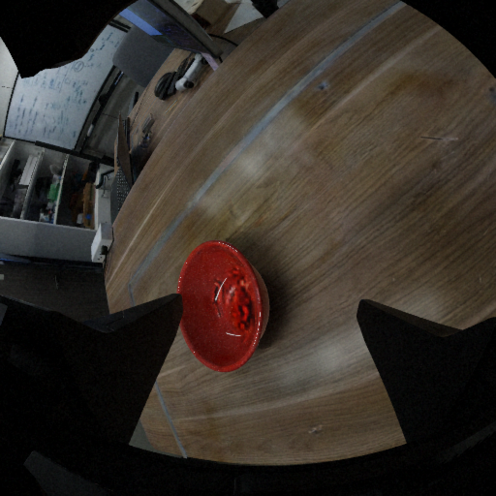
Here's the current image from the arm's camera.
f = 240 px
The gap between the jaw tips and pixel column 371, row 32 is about 39.8 cm.
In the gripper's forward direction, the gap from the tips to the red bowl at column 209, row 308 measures 21.3 cm.
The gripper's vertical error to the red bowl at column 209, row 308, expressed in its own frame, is 11.5 cm down.
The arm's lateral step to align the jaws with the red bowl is 7.7 cm to the left.
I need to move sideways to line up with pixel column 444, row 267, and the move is 16.9 cm to the right.
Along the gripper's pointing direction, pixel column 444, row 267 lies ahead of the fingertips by 6.5 cm.
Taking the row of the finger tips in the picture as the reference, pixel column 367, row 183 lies above it.
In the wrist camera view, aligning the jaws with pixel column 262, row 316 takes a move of 0.1 cm to the left and 6.4 cm down.
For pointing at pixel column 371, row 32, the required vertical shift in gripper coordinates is up.
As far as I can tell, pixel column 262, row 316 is 22.6 cm from the camera.
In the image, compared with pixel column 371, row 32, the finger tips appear lower.
